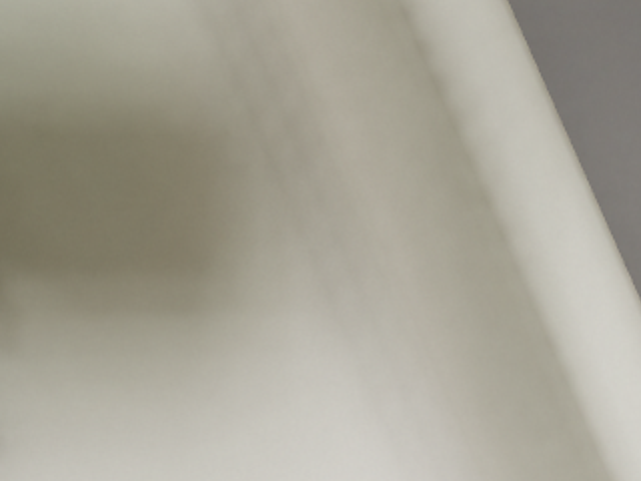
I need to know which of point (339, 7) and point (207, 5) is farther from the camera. point (207, 5)
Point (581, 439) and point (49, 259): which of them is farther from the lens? point (49, 259)
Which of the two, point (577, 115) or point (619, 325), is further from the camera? point (577, 115)
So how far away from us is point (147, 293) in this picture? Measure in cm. 27.3
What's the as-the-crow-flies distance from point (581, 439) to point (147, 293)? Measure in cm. 8.2
